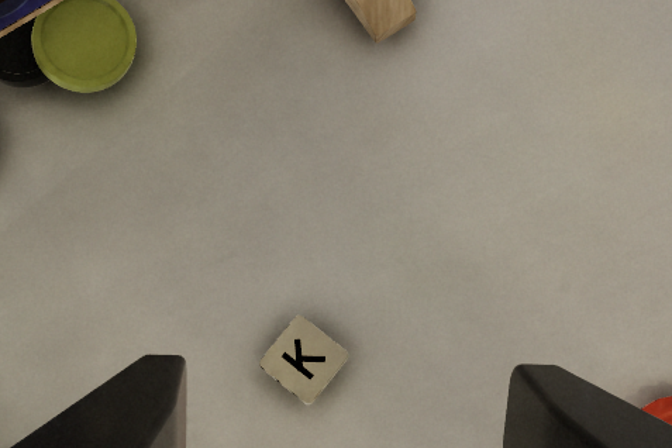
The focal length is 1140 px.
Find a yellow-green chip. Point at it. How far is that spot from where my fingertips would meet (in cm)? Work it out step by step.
Where the fingertips would meet: at (345, 411), depth ≈ 11.2 cm
Yellow-green chip: at (95, 59), depth ≈ 35.6 cm
Ahead = object depth - fingertip depth = 35.6 - 11.2 = 24.4 cm
Right of the fingertips ≈ -5.2 cm
Down from the fingertips ≈ -7.1 cm
Total distance = √(ahead² + right² + down²) = √(24.4² + (-5.2)² + (-7.1)²) = 25.9 cm
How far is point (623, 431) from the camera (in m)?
0.089
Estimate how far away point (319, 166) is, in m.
0.348
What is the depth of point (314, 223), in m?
0.344
